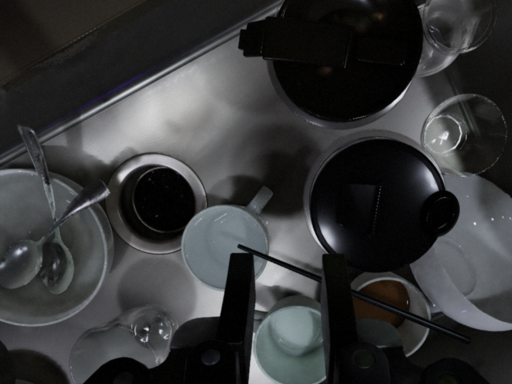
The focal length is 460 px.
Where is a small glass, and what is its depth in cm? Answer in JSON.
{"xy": [471, 119], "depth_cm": 47.0}
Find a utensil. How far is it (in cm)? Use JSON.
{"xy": [398, 310], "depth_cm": 46.0}
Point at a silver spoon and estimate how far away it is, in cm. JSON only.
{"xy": [40, 164], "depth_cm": 43.5}
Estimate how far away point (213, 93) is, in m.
0.499
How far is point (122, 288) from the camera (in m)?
0.549
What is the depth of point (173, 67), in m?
0.485
